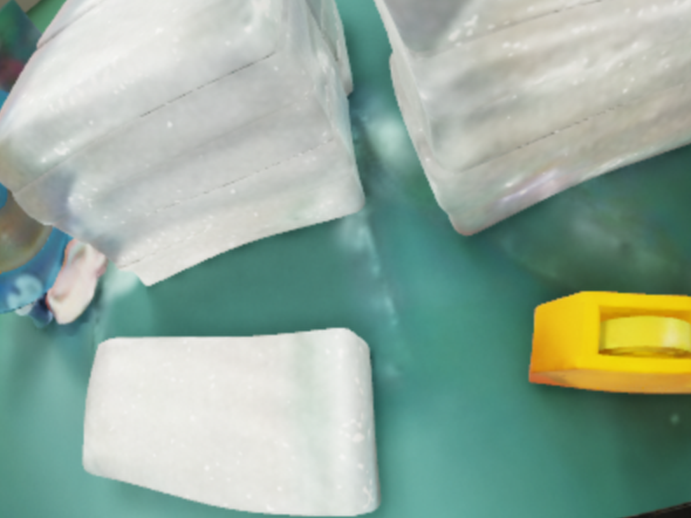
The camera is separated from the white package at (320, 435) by 12.5in.
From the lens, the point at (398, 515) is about 12.2in away.
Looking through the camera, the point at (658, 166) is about 13.3in away.
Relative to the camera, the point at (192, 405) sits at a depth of 14.5in.
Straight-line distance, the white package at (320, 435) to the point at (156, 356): 7.1in.
